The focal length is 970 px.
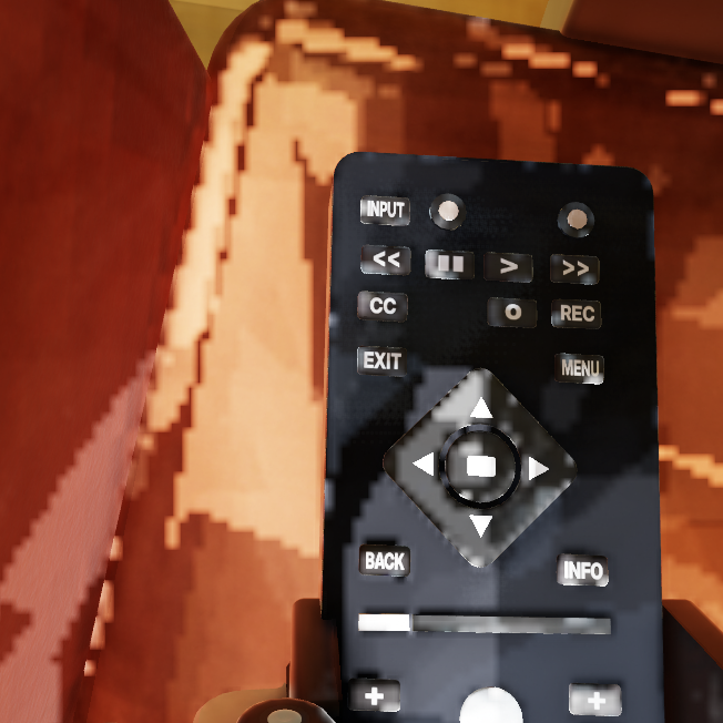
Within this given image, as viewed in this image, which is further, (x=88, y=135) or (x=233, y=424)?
(x=233, y=424)

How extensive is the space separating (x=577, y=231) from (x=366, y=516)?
2.26 inches

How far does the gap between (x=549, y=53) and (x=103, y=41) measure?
5.29 inches

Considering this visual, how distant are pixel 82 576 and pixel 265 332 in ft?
0.258

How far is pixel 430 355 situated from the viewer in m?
0.156

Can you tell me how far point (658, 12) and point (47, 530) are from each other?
0.661 feet

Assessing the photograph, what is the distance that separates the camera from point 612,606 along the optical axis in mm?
153

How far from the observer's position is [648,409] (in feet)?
0.516

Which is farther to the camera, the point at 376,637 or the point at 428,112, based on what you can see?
the point at 428,112

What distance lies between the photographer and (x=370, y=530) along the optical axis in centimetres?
15.2

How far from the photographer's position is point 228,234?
0.266m

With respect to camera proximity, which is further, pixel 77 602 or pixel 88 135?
pixel 77 602

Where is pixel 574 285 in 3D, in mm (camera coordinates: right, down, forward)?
(35, -12, 159)

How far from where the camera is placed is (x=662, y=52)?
0.917 feet

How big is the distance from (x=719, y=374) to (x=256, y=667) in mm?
141

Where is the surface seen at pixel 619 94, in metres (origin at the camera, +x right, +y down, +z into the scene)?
(0.071, -0.073, 0.267)

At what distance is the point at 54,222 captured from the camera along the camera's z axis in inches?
7.26

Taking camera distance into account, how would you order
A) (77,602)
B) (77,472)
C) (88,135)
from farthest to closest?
1. (77,602)
2. (77,472)
3. (88,135)

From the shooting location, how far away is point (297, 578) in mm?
251

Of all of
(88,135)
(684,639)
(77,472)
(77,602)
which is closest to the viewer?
(684,639)

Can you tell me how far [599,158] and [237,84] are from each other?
0.103 metres

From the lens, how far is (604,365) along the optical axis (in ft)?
0.518

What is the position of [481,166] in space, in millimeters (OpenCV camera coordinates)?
(20, -32, 160)
